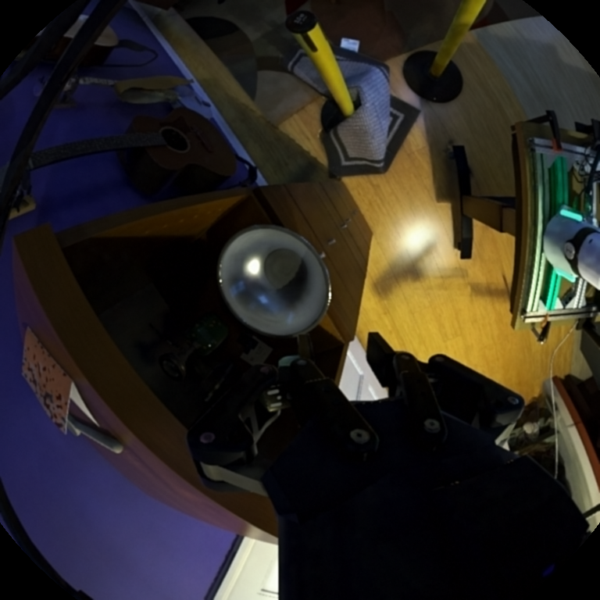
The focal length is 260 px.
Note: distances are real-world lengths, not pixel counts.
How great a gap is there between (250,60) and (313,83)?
1.662 ft

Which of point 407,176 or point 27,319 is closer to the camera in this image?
point 27,319

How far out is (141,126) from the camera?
1.777 ft

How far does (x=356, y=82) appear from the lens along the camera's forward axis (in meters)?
0.887

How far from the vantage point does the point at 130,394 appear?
0.137 meters

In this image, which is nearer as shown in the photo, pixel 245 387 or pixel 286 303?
pixel 245 387

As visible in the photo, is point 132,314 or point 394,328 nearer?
point 132,314

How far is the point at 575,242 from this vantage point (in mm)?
314

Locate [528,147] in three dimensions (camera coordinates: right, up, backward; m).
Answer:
(0.578, 0.386, -0.383)

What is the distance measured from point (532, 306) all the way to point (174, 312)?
1.001m

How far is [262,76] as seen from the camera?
114.7 centimetres

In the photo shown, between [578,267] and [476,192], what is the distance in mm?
1062

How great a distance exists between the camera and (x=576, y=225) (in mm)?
321

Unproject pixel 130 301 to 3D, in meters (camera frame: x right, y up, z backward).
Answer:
(-0.403, -0.005, -0.523)

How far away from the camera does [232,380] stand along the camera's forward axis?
614 mm

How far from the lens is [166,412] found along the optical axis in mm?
153

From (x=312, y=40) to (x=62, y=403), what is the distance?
0.703 m
